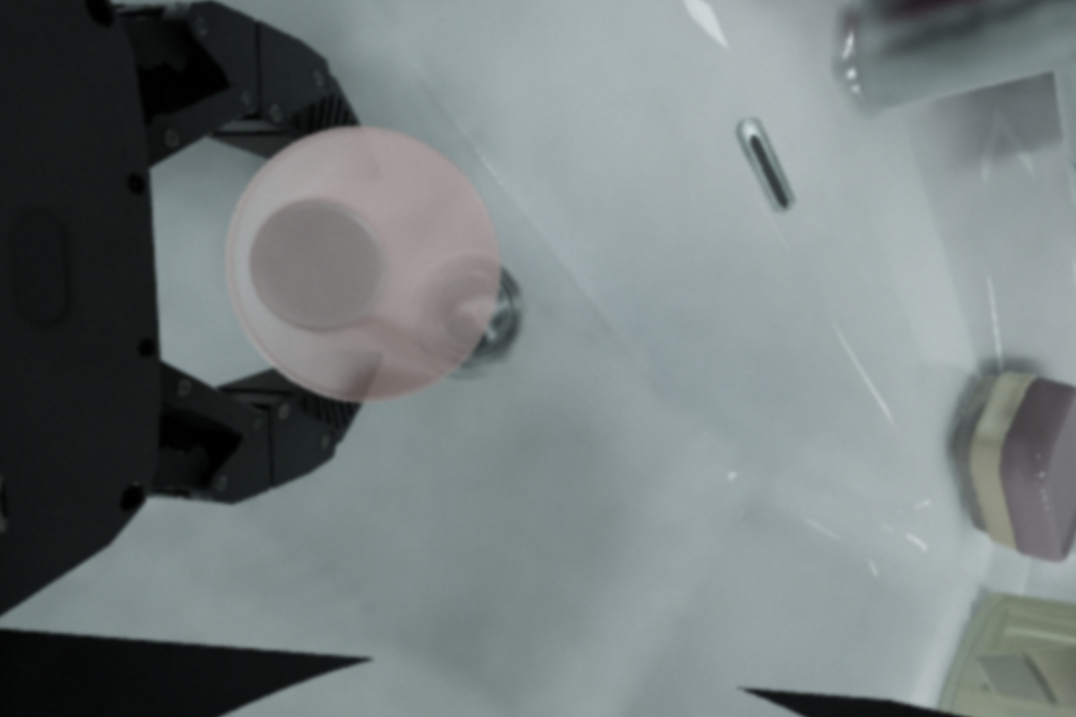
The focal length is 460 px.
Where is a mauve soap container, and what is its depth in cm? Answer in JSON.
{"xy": [1049, 466], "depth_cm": 22.6}
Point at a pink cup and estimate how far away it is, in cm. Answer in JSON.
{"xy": [353, 305], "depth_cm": 22.1}
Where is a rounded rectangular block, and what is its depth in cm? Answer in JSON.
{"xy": [997, 393], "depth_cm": 25.4}
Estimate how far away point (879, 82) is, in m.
0.167
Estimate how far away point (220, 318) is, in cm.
19.8
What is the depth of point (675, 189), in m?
0.201
